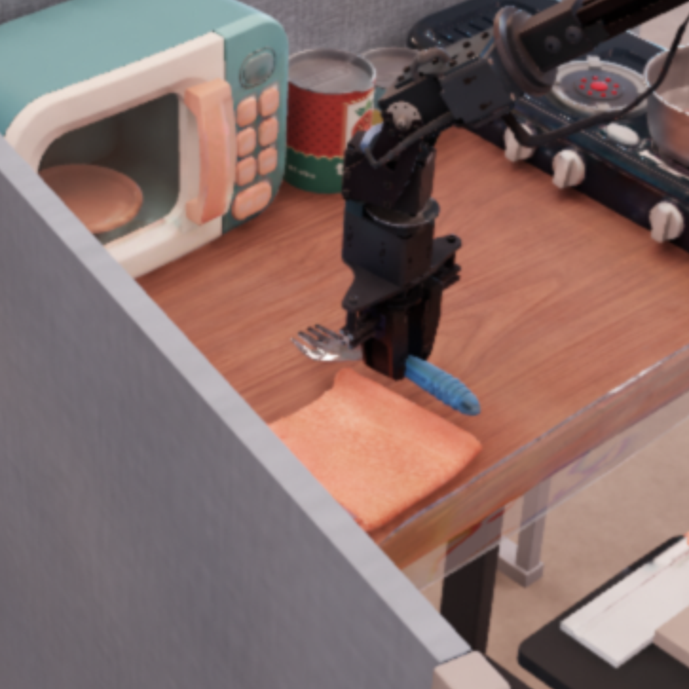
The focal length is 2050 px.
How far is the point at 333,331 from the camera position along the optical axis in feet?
4.335

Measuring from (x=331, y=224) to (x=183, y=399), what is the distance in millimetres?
486

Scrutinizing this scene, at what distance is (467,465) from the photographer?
1216mm

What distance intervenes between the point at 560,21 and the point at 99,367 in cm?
29.3

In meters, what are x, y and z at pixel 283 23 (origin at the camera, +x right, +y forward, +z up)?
(-0.044, 1.511, 0.234)

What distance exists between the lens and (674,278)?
54.87 inches

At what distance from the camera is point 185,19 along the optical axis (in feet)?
4.364

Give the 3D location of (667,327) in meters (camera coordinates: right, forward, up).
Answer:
(0.212, 1.345, 0.011)

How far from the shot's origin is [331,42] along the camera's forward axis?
1558 millimetres

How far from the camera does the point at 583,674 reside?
3.562 ft

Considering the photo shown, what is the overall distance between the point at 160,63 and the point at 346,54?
213 mm

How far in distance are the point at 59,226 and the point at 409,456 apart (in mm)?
272

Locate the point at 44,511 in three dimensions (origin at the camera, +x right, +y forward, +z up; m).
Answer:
(-0.170, 1.179, -0.095)

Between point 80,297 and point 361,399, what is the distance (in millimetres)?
263

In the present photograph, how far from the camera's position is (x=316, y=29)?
1539 mm

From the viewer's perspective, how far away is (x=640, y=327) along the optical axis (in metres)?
1.343

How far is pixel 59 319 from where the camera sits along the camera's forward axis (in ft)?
3.508
